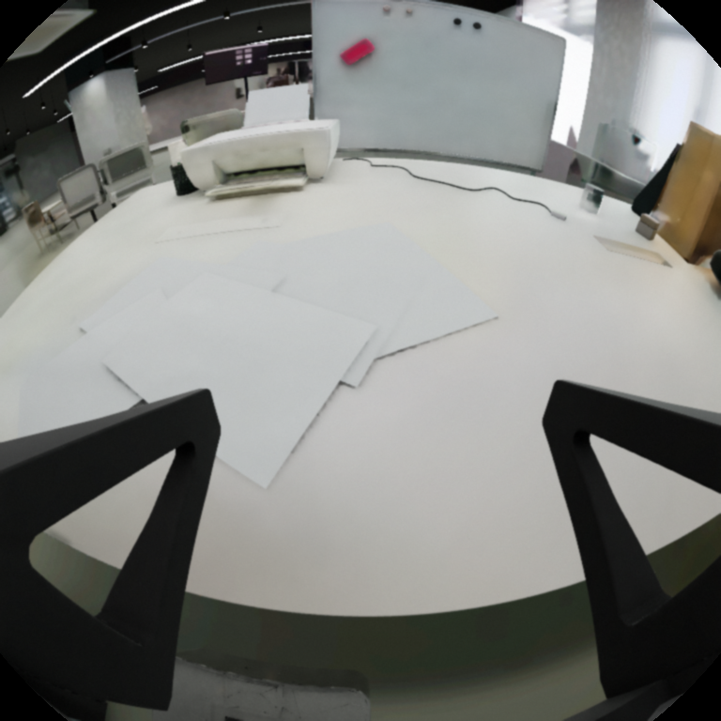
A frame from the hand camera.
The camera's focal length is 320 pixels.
how much sideways and how much vertical for the gripper to target the point at (259, 427) -> Left 9.7 cm, down 13.2 cm
Is the paper sheet near (280, 363) or the point at (318, 281) nearer my end effector? -> The paper sheet near (280, 363)
Is the point at (278, 279) rightward of where the gripper currently is? (Y/N) -> N
how far do I still have to push forward to be even with the point at (278, 279) -> 36.8 cm
How far should the end effector advance along its axis to be level with the point at (259, 427)? -> 15.3 cm
